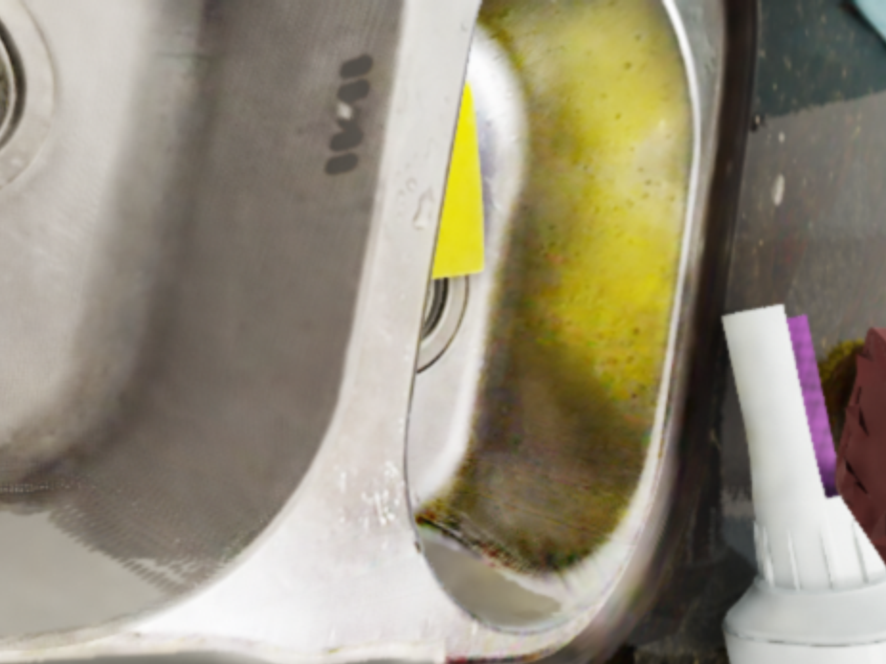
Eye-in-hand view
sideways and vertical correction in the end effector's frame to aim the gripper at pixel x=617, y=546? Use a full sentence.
Aligning the claw with pixel x=617, y=546 in the tool frame takes 9.1 cm right and 26.2 cm down.

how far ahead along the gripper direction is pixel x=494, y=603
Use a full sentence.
Depth-wise, along the approach, pixel x=494, y=603 lies in front of the fingers by 28.5 cm.

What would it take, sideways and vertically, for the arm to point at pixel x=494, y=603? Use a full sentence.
Relative to where the gripper currently aims, pixel x=494, y=603 lies 2.6 cm right and 27.5 cm down.

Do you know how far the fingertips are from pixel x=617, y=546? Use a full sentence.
The separation between the fingertips and pixel x=617, y=546 measures 41.9 cm.

